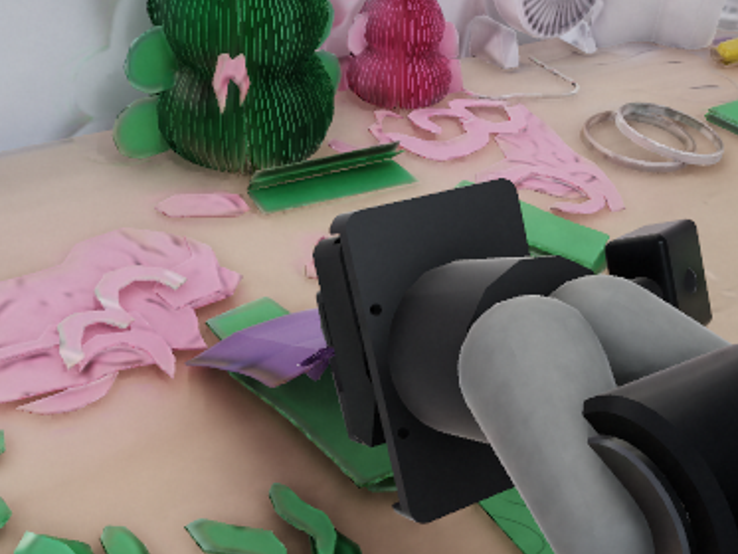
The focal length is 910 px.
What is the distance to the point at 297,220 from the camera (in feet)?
1.83

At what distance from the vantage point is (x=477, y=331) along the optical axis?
0.24 metres

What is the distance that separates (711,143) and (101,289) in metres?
0.47

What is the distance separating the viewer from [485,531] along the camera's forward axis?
1.234 feet

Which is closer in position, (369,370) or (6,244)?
(369,370)

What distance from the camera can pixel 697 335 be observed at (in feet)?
0.76

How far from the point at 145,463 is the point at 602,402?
24.8 centimetres

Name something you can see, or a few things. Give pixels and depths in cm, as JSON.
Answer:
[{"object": "purple sheet", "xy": [276, 365], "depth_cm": 37.7}, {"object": "green pleated paper animal", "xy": [234, 93], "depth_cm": 56.7}]

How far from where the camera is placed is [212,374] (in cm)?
44.2

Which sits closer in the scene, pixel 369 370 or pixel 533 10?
pixel 369 370

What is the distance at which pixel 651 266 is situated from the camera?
31.2 cm

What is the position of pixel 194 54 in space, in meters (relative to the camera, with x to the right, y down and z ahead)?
(-0.103, -0.132, 0.551)

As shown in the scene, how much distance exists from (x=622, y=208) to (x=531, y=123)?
0.407 ft

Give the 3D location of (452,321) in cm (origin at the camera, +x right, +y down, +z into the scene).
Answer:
(2.3, 1.2, 25.2)

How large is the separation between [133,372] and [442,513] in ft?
0.67

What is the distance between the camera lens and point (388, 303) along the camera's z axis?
28.4cm

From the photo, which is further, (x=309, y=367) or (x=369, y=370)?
(x=309, y=367)

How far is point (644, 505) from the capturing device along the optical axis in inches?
7.41
